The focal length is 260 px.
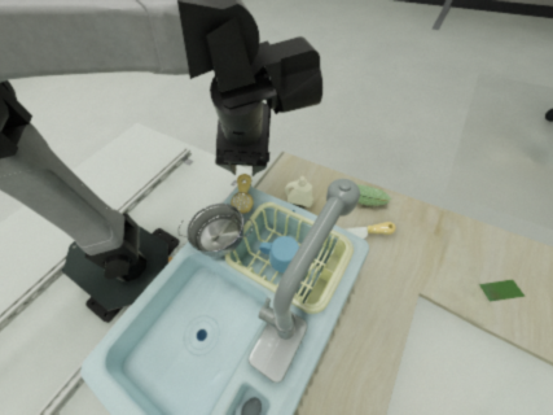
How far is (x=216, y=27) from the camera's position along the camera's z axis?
207 millimetres

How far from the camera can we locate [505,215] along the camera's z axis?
144.4cm

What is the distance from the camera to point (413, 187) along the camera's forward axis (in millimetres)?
1574

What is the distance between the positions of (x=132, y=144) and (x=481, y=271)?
0.913 m

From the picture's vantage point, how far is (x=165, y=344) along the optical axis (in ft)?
1.332

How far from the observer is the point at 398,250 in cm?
52.3

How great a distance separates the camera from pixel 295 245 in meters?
0.450

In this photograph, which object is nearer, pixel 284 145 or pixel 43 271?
pixel 43 271

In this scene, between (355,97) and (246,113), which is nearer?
(246,113)

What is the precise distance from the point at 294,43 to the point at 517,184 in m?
1.900

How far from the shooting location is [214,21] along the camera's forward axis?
0.665 ft

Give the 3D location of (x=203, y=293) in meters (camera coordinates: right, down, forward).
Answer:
(-0.132, 0.155, 0.452)

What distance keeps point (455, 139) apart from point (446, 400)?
187.1cm

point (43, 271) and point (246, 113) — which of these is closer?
point (246, 113)

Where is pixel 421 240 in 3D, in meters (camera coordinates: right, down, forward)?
(0.293, 0.067, 0.535)

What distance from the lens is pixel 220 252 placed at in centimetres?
40.7

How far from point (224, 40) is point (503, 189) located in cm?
190.2

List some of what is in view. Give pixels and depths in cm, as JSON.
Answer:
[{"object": "yellow dish rack", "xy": [327, 288], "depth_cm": 38.8}, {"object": "yellow brush", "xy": [244, 202], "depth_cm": 45.9}, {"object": "grey faucet", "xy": [280, 346], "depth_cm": 33.5}, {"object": "silver metal pot", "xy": [224, 234], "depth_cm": 44.8}, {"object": "toy knife", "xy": [380, 228], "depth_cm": 53.6}]
